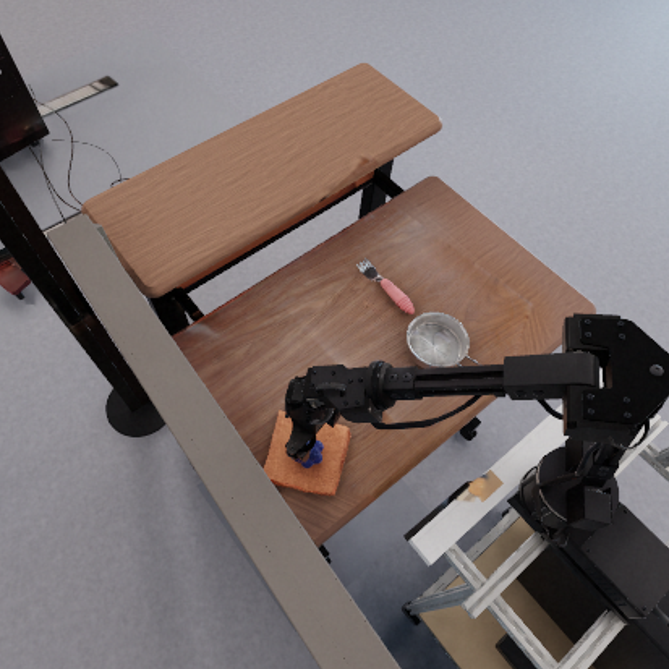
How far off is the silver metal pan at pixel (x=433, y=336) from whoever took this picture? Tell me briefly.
It's roughly 882 millimeters from the lens.

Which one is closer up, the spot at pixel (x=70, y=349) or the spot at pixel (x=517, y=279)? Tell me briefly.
The spot at pixel (x=517, y=279) is closer to the camera.

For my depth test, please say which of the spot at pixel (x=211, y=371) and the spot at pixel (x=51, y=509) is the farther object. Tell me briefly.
The spot at pixel (x=51, y=509) is farther.

